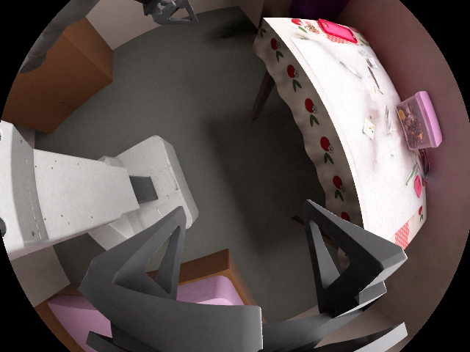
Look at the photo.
How far does the hand need to go straight ahead to be even with the white cloth seen at (335, 80)?
Options: 32.1 centimetres | 62.5 centimetres | 121.4 centimetres
Answer:
32.1 centimetres
How far do I shift left or right to line up with pixel (57, 205)?
Options: 35.1 centimetres left | 35.1 centimetres right
Answer:
35.1 centimetres left
Along the approach direction, how far must the gripper still advance to reach pixel (59, 210)?
Options: 2.0 centimetres | 3.3 centimetres | 5.4 centimetres
Answer:
3.3 centimetres
to reach the white cloth seen at (335, 80) do the jaws go right?
Options: Yes | No
Answer:
Yes
does the tool need to go right to center on pixel (300, 86)
Options: No | Yes
Answer:
Yes
How far forward until the jaws are level with pixel (57, 205)?
Options: 0.8 centimetres | 1.7 centimetres | 3.6 centimetres | 0.4 centimetres
Answer:
3.6 centimetres
need to line the fingers up with pixel (59, 210), which way, left or right?
Options: right | left
Answer:
left
How far in front of the end effector tip, along its axis, is pixel (300, 86)?
Options: 35.1 centimetres | 76.4 centimetres
Answer:
35.1 centimetres
